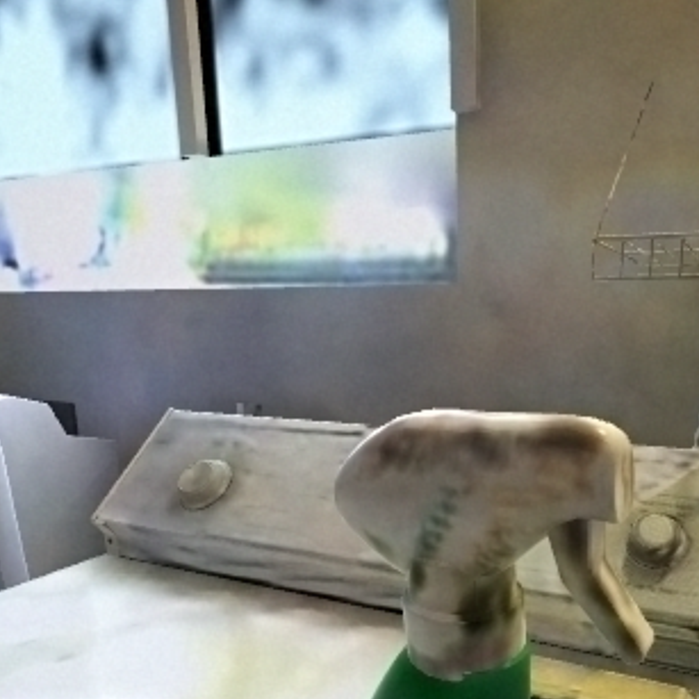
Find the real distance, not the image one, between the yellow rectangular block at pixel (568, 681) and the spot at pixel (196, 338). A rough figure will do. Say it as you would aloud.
thirty-nine inches
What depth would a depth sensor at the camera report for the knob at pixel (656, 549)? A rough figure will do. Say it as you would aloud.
seventeen inches
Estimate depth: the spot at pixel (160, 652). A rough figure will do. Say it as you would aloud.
twenty-two inches
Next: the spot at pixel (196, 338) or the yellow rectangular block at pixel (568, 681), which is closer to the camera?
the yellow rectangular block at pixel (568, 681)
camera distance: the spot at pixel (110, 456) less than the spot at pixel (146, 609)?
no
